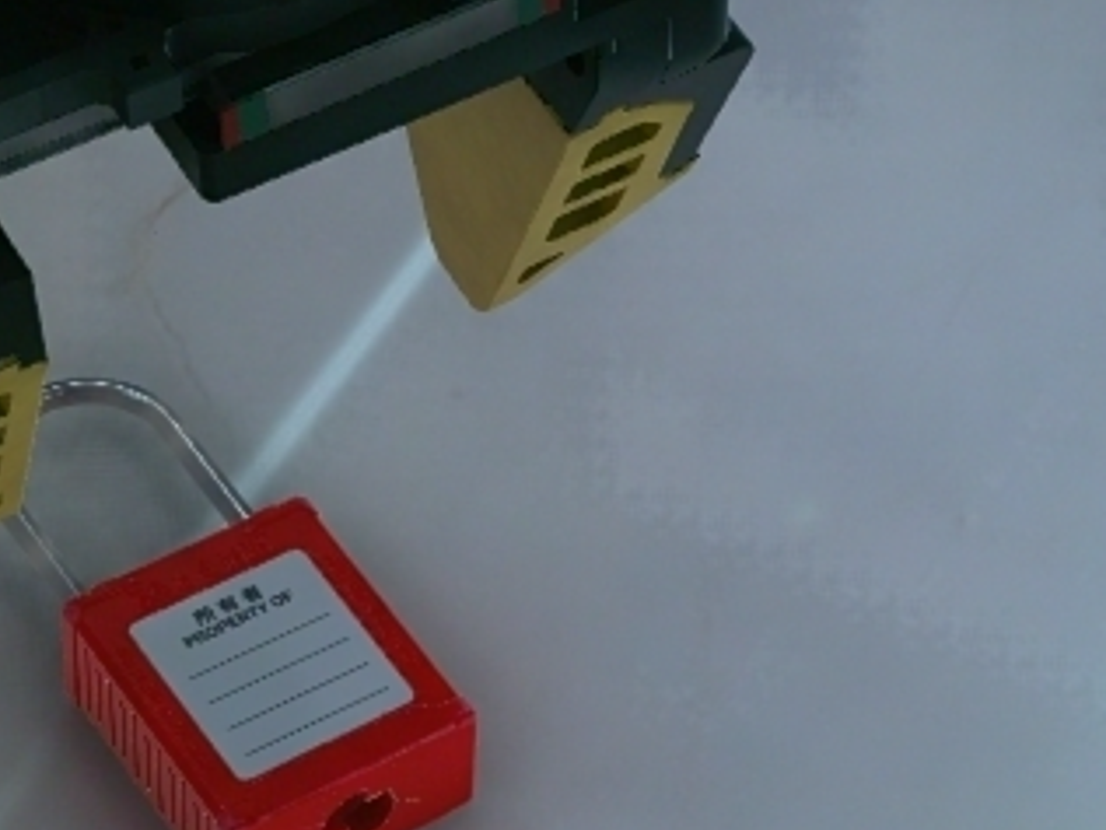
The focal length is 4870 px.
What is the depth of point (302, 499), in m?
0.675
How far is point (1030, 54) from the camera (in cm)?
77.4
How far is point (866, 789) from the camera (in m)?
0.674
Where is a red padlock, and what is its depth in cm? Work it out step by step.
Position in the image: (215, 635)
Opposite edges: (87, 717), (335, 536)
Size in pixels = sqrt((335 - 87)^2 + (717 - 536)^2) = 307 px
Physical size: about 4.2 cm
Distance = focal length * physical size / size in pixels = 4870 * 4.2 / 307 = 66.6 cm
